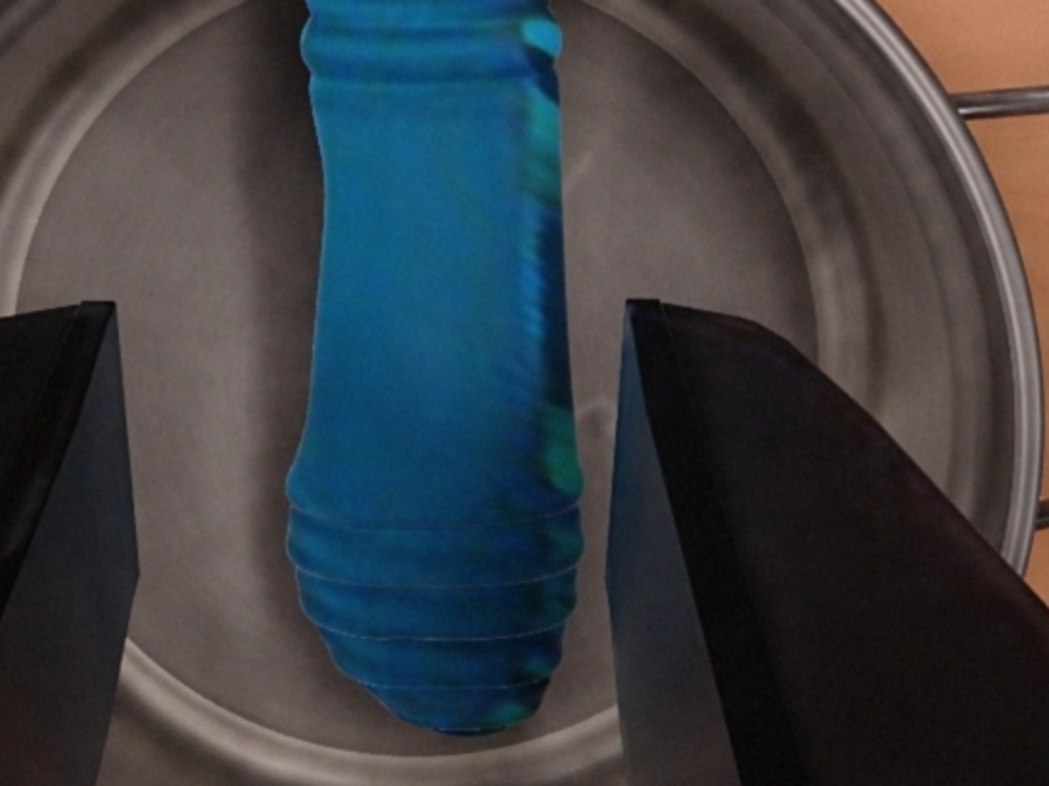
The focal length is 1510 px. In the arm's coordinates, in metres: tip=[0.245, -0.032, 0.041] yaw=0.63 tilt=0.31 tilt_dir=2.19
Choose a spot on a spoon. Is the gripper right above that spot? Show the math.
Spoon: at (459, 415)
Spot straight below the gripper: (380, 416)
Gap right in the image ≈ 0.006 m
Gap up in the image ≈ 0.000 m
Image right, in the arm's axes = (cos(yaw), sin(yaw)) = (cos(0.63), sin(0.63)) = (0.808, 0.589)
Image up, in the arm's axes = (-sin(yaw), cos(yaw)) = (-0.589, 0.808)
Move = gap right × image right + gap up × image up = 0.006 × (0.808, 0.589) + 0.000 × (-0.589, 0.808) = (0.005, 0.004) m
Goal = tip + move = (0.245, -0.032) + (0.005, 0.004) = (0.250, -0.028) m
Distance to move = √(0.005² + 0.004²) = 0.006 m
Lined up (within 0.02 m)? 0.006 < 0.02, so yes
